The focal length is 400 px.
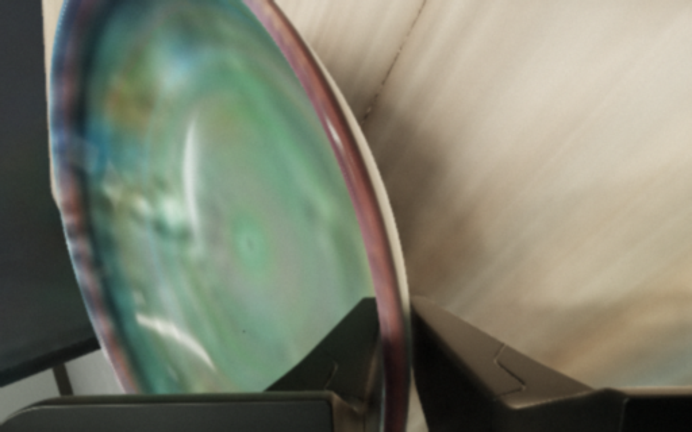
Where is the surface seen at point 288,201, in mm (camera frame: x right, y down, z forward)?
(-21, -5, 148)

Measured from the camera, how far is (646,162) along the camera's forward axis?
0.342 feet

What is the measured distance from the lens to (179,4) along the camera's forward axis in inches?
5.12

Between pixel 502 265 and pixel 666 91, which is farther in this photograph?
pixel 502 265

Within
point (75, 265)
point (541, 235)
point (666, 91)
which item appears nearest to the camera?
point (666, 91)

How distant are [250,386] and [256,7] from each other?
161 mm

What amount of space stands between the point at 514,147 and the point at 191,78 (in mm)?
124

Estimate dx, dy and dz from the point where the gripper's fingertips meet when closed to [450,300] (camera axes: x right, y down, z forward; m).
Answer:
(0.029, 0.006, 0.049)

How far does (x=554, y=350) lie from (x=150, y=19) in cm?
17.9

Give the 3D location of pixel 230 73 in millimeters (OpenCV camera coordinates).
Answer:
(-41, -51, 145)

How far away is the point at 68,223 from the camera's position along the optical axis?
211 mm

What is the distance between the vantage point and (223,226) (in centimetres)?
18.5

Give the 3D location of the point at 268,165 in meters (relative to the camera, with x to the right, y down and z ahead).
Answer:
(-0.029, -0.019, 0.151)

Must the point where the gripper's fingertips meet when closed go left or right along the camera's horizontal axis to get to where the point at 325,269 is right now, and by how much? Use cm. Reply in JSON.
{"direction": "left", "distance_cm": 1.8}

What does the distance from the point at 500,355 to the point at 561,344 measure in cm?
7.9

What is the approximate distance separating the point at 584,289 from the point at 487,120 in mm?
60

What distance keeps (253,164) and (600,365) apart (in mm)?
136

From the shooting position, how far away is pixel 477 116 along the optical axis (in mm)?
133

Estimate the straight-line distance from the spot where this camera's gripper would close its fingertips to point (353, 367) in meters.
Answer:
0.044

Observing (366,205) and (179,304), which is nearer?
(366,205)

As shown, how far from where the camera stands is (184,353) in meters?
0.210

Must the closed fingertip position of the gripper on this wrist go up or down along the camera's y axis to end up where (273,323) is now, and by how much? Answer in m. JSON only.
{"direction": "down", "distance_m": 0.019}

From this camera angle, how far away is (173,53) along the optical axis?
0.155 metres

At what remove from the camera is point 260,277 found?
0.173 meters

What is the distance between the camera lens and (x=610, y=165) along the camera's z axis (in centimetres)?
11.0

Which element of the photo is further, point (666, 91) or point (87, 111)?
point (87, 111)

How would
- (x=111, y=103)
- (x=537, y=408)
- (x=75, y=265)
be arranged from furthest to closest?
(x=75, y=265), (x=111, y=103), (x=537, y=408)
